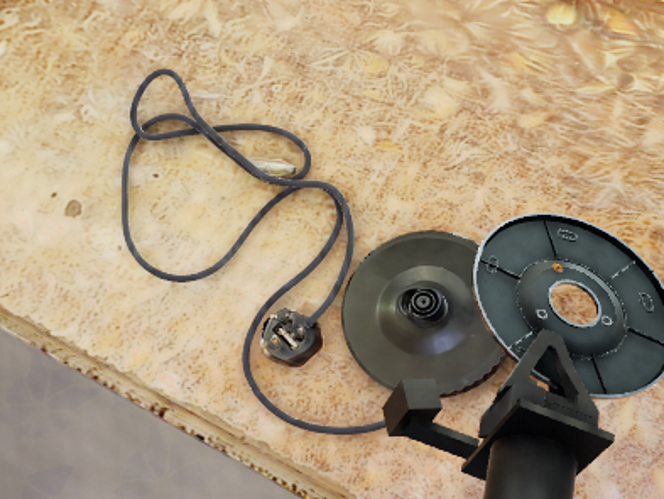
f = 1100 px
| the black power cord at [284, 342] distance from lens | 99 cm |
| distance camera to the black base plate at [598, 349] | 84 cm |
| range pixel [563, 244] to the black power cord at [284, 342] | 26 cm |
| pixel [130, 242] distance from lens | 103 cm |
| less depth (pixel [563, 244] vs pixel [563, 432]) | pixel [563, 432] |
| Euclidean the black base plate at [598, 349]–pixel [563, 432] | 12 cm |
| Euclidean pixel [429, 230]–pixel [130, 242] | 28 cm |
